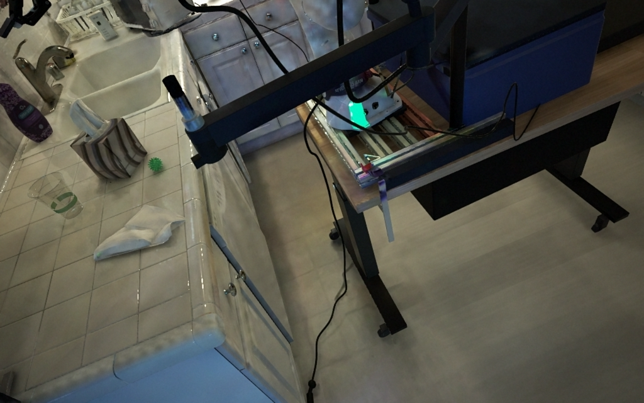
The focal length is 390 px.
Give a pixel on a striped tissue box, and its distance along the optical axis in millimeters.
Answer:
(112, 160), 1069 millimeters

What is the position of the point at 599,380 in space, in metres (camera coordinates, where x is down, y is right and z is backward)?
(0.599, 0.928, -1.296)

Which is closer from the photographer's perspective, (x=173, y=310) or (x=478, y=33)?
(x=173, y=310)

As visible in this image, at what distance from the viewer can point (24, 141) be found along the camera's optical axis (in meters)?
1.433

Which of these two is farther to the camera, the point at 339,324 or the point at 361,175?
the point at 339,324

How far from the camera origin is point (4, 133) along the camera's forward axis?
1351 millimetres

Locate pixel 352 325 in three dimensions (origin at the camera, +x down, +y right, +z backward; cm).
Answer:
(52.0, 12.8, -162.9)

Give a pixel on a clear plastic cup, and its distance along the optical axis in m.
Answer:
(43, 191), 1.025 m

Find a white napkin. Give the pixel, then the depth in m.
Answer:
[160, 221], 0.952 m

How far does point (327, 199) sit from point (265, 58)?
34.59 inches

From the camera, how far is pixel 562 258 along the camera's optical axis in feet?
5.278

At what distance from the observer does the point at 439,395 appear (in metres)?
1.377

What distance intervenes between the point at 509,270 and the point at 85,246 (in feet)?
5.050

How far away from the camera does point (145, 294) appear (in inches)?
31.97

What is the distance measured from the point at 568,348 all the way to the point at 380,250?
81.0cm

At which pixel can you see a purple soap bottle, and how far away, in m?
[17, 113], 1.317 m

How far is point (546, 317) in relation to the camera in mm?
1470

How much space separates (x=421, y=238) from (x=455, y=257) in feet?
0.584

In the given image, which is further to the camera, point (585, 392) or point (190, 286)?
point (585, 392)

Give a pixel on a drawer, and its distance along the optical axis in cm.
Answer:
(202,43), 205.2 cm

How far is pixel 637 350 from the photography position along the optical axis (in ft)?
4.356

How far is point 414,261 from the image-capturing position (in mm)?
1766
